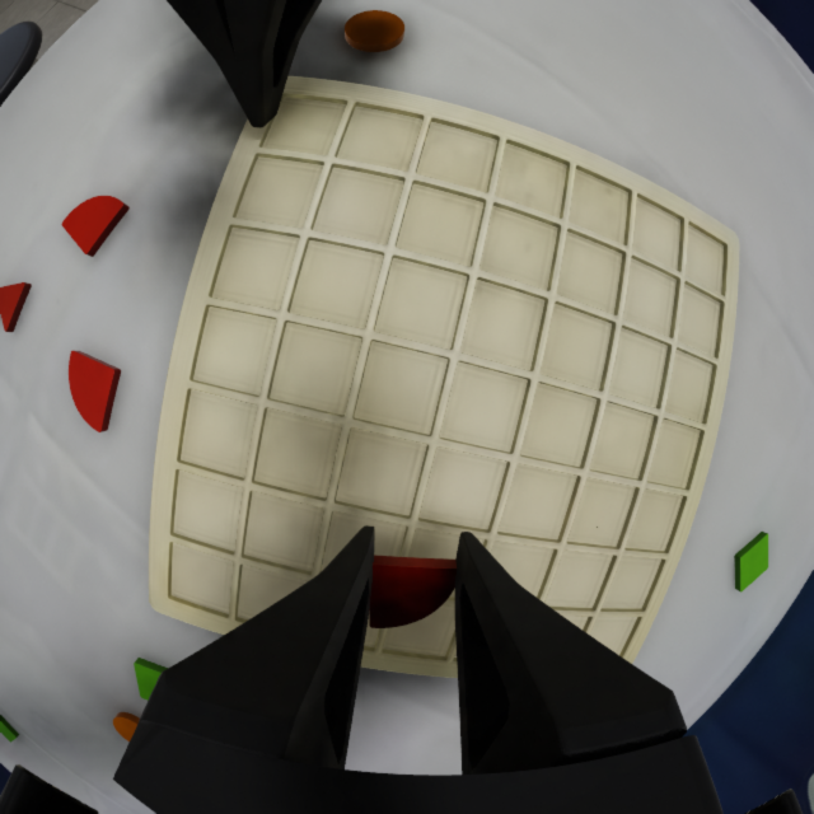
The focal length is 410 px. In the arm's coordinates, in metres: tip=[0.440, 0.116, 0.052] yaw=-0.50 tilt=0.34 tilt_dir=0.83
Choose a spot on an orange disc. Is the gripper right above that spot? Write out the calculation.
Orange disc: pixel (365, 31)
Spot straight below the gripper: (408, 513)
Gap right in the image ≈ -0.030 m
Gap up in the image ≈ 0.193 m
Image right, in the arm's axes = (cos(yaw), sin(yaw)) = (cos(-0.50), sin(-0.50)) = (0.878, -0.479)
Image up, in the arm's axes = (-sin(yaw), cos(yaw)) = (0.479, 0.878)
Move = gap right * image right + gap up * image up = -0.030 * (0.878, -0.479) + 0.193 * (0.479, 0.878) = (0.066, 0.184) m
New position = tip + move = (0.440, 0.116) + (0.066, 0.184) = (0.506, 0.300) m
Length of the move = sqrt(0.066^2 + 0.184^2) = 0.195 m
Lined up (within 0.02 m)? 0.195 >= 0.02, so no
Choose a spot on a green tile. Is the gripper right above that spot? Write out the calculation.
Green tile: pixel (751, 567)
Spot straight below the gripper: (408, 513)
Gap right in the image ≈ 0.189 m
Gap up in the image ≈ -0.039 m
Image right, in the arm's axes = (cos(yaw), sin(yaw)) = (cos(-0.50), sin(-0.50)) = (0.878, -0.479)
Image up, in the arm's axes = (-sin(yaw), cos(yaw)) = (0.479, 0.878)
Move = gap right * image right + gap up * image up = 0.189 * (0.878, -0.479) + (-0.039) * (0.479, 0.878) = (0.147, -0.125) m
New position = tip + move = (0.440, 0.116) + (0.147, -0.125) = (0.587, -0.009) m
Length of the move = sqrt(0.147^2 + (-0.125)^2) = 0.193 m
Lined up (within 0.02 m)? 0.193 >= 0.02, so no
